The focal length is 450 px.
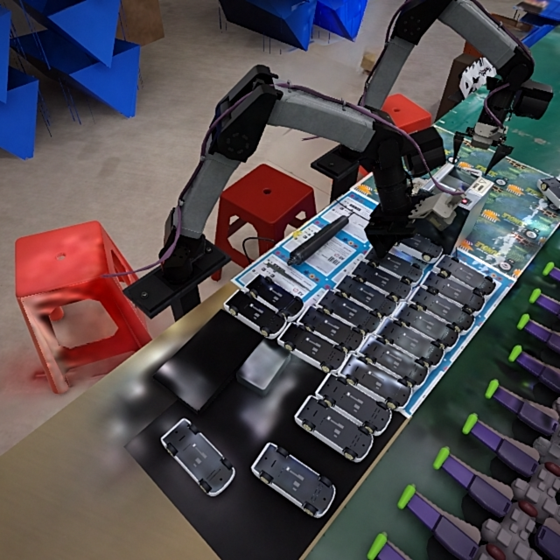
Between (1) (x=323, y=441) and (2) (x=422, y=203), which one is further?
(2) (x=422, y=203)

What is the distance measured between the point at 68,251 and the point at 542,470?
52.21 inches

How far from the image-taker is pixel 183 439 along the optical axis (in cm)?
71.9

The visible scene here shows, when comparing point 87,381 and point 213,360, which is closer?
point 213,360

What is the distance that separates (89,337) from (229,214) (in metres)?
0.726

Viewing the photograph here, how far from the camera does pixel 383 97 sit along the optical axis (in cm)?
110.2

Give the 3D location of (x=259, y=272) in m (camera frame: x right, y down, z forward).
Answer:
(-0.046, -0.016, 0.995)

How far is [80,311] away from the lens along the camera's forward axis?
71.09 inches

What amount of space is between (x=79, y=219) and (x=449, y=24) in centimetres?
180.9

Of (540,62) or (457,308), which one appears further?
(540,62)

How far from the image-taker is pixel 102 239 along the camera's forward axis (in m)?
1.433

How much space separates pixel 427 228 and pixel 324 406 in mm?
491

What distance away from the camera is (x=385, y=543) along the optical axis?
0.641 meters

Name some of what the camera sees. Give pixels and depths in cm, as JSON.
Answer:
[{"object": "small grey block", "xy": [263, 371], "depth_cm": 80.8}, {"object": "black rectangular block", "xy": [217, 353], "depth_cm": 83.8}, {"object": "black electric screwdriver", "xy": [301, 255], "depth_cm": 98.6}, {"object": "red stool", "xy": [40, 284], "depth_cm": 130.5}, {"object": "upside-down toy car", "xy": [304, 482], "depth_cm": 68.2}]

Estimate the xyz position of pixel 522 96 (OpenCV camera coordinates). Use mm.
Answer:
(552, -417, 1020)

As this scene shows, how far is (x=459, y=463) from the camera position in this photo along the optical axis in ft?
2.343

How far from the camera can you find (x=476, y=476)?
2.283 feet

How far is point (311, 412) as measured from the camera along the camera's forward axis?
75.2cm
